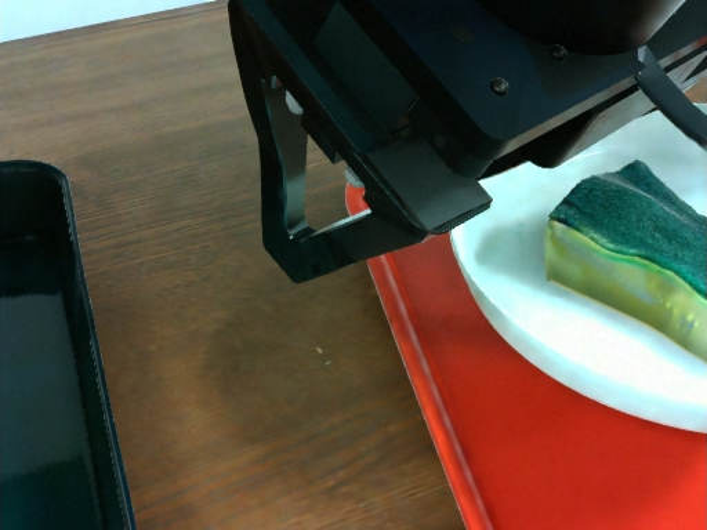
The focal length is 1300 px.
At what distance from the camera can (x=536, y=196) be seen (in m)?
0.500

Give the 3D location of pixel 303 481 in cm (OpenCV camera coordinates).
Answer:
(-1.9, 7.9, 47.8)

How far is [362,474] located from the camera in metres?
0.482

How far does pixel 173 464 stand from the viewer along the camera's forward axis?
0.484 metres

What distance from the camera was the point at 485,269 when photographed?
460 mm

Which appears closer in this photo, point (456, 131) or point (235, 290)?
point (456, 131)

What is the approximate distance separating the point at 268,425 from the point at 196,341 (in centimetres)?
6.1

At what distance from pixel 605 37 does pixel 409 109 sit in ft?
0.140

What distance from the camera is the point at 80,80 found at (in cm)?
73.5

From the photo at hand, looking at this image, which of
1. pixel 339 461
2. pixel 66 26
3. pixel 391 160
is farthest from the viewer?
pixel 66 26

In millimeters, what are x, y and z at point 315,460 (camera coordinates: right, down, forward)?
(-14, 73, 487)

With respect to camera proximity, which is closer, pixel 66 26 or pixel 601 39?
pixel 601 39

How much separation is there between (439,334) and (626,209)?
13.1 centimetres

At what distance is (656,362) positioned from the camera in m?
0.421

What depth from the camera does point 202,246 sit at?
23.69 inches

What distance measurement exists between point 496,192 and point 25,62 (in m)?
0.366

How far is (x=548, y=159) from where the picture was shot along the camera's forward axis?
0.920 feet

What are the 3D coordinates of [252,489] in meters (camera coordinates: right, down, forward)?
(-0.037, 0.082, 0.474)

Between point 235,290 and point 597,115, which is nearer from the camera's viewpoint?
point 597,115

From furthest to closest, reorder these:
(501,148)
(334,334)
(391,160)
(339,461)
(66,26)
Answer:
(66,26), (334,334), (339,461), (391,160), (501,148)

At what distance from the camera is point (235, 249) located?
601 mm

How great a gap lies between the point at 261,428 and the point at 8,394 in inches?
3.86

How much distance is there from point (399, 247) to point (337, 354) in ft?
0.881
